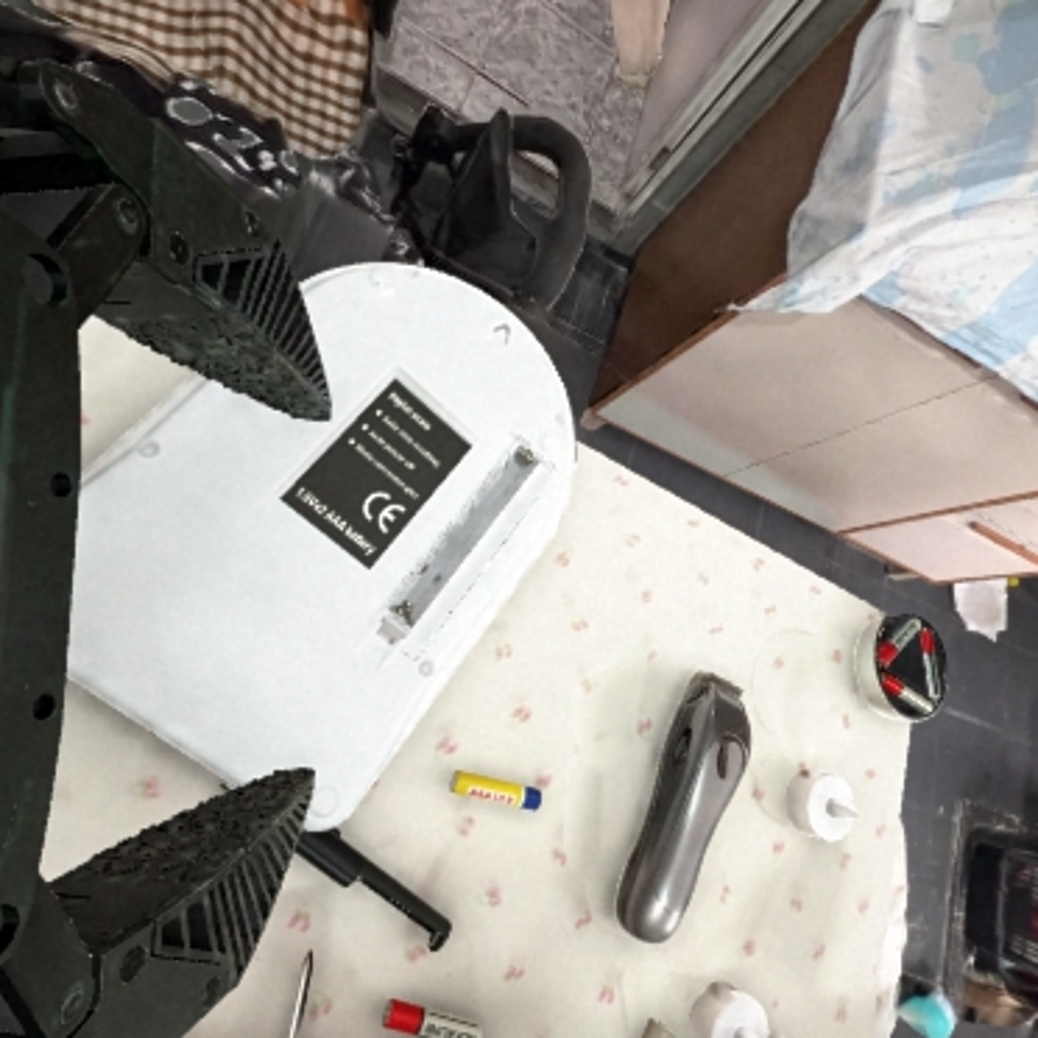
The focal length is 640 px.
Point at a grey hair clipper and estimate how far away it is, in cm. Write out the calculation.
Location: (715, 749)
Edge pixels: (642, 943), (730, 680)
Size in the image = √((730 - 642)² + (943 - 680)²) = 277 px
Actual size ≈ 13.3 cm
Depth = focal length · actual size / size in the image = 640 · 13.3 / 277 = 30.7 cm
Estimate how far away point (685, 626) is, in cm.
36.1
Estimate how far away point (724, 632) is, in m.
0.372
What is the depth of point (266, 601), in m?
0.242
